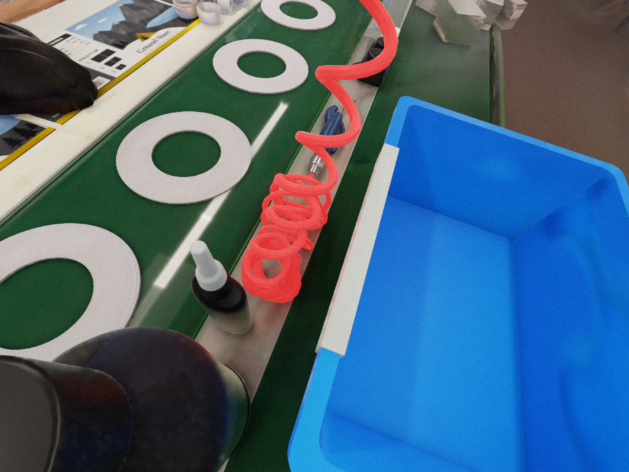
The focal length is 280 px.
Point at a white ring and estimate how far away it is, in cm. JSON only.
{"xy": [225, 66], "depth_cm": 57.0}
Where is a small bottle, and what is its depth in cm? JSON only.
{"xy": [230, 300], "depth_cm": 23.3}
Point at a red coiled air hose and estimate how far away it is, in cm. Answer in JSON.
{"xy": [264, 244], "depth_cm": 27.6}
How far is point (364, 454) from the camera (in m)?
0.147
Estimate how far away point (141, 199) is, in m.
0.392
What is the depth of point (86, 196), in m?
0.383
